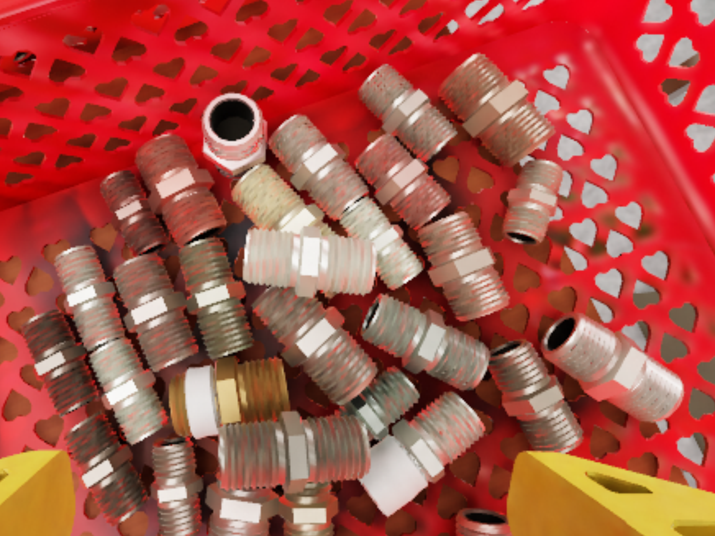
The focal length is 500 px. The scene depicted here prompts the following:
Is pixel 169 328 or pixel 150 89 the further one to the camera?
pixel 150 89

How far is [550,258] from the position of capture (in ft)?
0.72

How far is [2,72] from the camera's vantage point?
0.12 metres

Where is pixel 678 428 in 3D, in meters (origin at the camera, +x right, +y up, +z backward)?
(0.114, -0.057, -0.219)

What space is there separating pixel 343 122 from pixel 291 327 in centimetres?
9.0

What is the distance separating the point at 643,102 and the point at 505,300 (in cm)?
10.8

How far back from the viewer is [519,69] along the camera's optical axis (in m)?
0.23

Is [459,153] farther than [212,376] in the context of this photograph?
Yes

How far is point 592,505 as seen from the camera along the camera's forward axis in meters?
0.07

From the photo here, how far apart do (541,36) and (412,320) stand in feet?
0.46

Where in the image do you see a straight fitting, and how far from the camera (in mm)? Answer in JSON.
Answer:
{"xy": [418, 194], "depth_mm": 192}

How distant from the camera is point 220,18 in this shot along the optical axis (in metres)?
0.14

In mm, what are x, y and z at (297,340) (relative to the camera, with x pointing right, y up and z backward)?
(-22, -24, -176)

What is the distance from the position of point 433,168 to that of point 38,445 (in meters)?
0.19

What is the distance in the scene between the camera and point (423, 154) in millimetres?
202

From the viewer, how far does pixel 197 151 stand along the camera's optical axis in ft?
0.65

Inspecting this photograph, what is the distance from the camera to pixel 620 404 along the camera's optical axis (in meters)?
0.20
